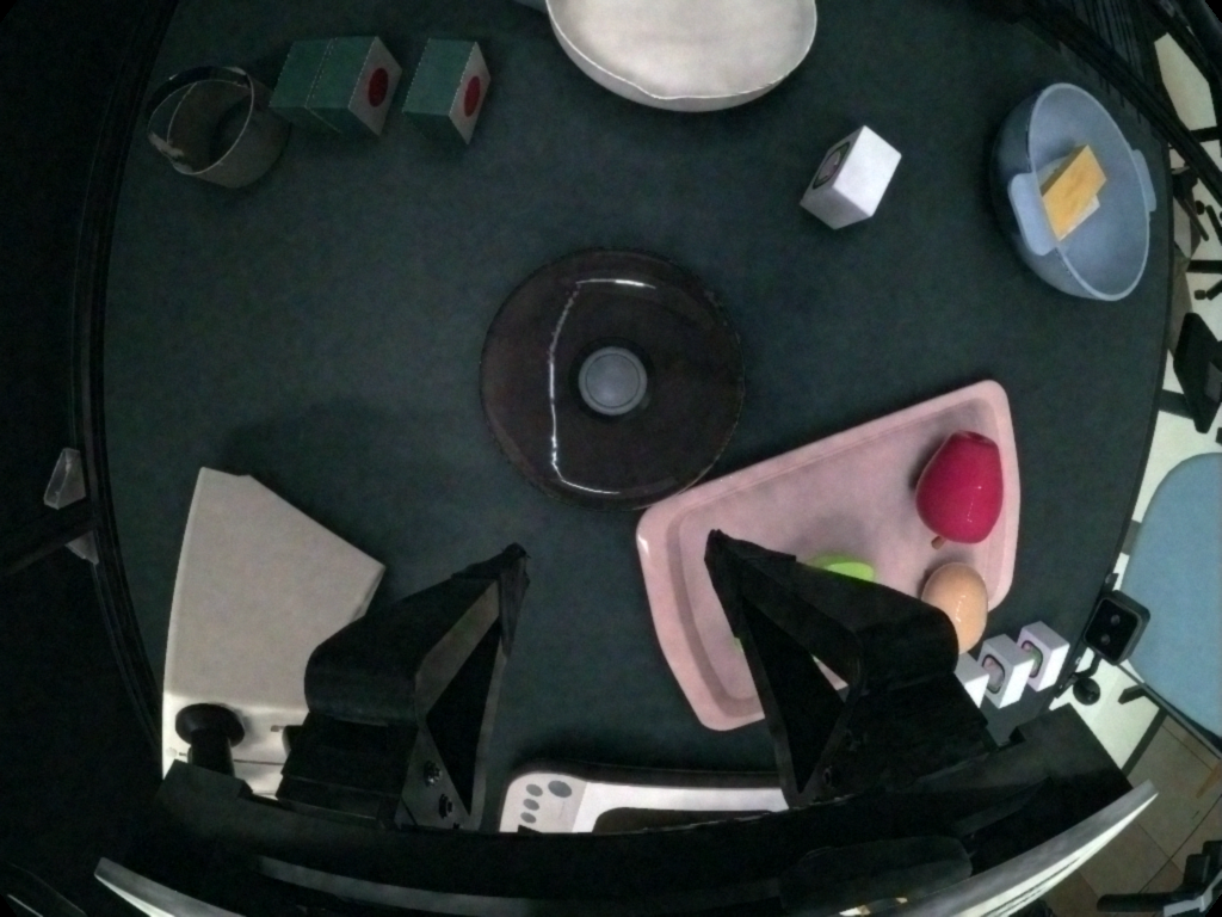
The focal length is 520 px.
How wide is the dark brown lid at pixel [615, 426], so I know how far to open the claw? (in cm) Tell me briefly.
The real width of the dark brown lid at pixel [615, 426] is roughly 11.1 cm.
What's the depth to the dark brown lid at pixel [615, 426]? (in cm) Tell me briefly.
The distance between the lens and the dark brown lid at pixel [615, 426] is 21.0 cm.
